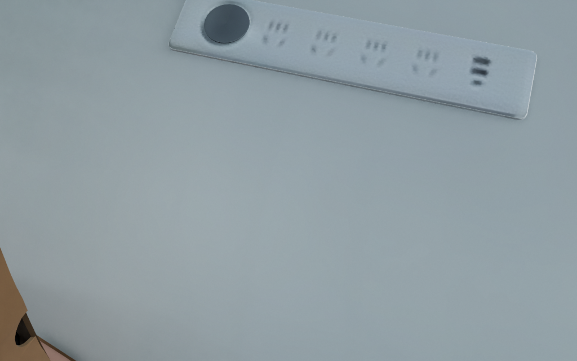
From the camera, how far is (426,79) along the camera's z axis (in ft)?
1.680

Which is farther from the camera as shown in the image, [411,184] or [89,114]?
[89,114]

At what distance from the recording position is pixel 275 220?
1.589 feet

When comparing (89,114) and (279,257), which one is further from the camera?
(89,114)

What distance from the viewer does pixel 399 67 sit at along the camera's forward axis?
51.8cm

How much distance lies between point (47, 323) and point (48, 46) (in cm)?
24.0

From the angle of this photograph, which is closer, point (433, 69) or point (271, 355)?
point (271, 355)

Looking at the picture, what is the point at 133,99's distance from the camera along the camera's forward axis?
0.534 m

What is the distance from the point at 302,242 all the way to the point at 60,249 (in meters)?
0.184

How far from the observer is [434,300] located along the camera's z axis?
452 mm

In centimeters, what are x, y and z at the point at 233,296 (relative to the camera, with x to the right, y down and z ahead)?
(-3.9, 8.3, 46.6)

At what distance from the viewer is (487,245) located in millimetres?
462

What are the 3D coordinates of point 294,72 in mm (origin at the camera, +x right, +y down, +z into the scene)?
(5, -87, 526)

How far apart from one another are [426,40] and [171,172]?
230 millimetres

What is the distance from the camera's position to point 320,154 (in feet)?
1.641

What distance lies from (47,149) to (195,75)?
0.133 meters

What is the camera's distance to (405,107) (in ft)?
1.666
